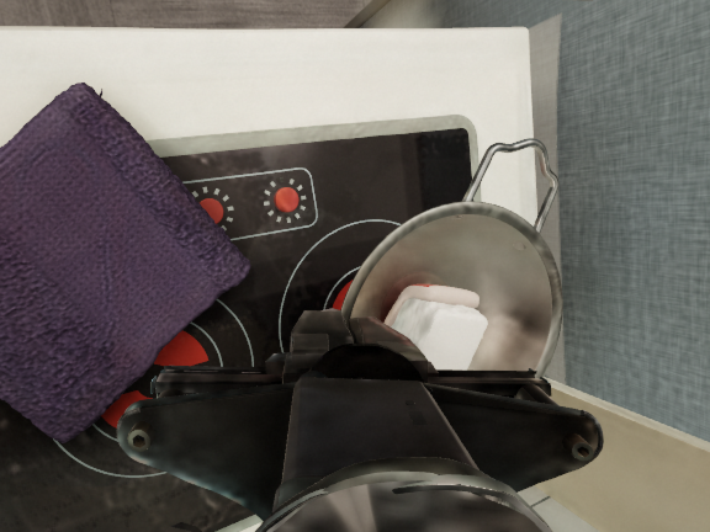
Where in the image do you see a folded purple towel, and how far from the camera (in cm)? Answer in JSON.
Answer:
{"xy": [33, 266], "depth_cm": 13.7}

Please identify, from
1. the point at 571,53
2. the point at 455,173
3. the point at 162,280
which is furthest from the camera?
the point at 571,53

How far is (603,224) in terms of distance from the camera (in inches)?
13.08

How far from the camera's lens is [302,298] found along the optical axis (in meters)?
0.21

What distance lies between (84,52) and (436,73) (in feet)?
0.57

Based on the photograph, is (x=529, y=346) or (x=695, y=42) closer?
(x=529, y=346)

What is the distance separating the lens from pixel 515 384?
10.7cm

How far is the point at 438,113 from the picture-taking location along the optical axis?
0.24 m

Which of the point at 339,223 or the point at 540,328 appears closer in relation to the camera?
the point at 540,328

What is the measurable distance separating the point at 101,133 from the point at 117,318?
0.07 metres

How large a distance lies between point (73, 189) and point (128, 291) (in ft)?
0.14

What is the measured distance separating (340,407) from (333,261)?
0.14m

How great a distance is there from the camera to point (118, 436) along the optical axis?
0.08 meters

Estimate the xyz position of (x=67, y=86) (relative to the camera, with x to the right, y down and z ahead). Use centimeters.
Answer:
(-11.5, -7.2, 15.5)

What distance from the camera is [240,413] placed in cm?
8.4

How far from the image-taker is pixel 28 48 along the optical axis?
0.484 feet

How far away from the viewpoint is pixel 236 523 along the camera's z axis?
20.4 cm

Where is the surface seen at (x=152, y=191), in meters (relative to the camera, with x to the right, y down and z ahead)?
(-0.078, -0.029, 0.152)
